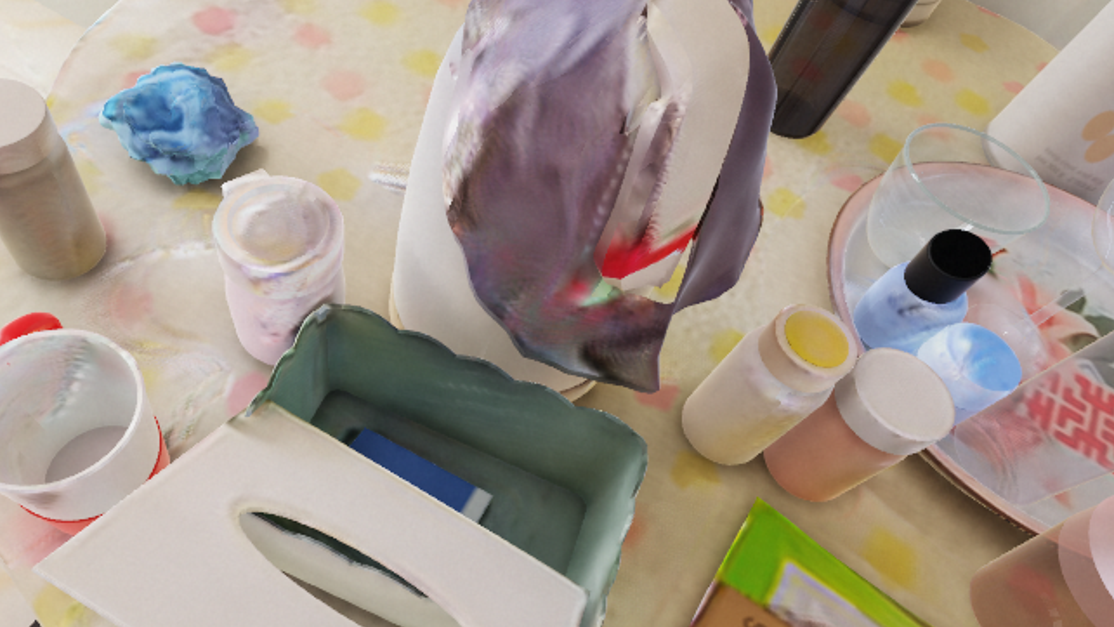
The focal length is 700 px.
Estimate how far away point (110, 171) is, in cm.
46.0
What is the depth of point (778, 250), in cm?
51.4
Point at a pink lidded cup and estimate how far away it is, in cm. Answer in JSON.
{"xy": [1055, 580], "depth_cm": 33.5}
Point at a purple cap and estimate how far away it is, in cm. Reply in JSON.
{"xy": [504, 160], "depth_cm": 26.7}
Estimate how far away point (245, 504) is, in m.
0.260
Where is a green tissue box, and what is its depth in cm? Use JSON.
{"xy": [143, 553], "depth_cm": 23.1}
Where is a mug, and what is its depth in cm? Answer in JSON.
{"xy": [37, 438], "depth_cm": 33.8}
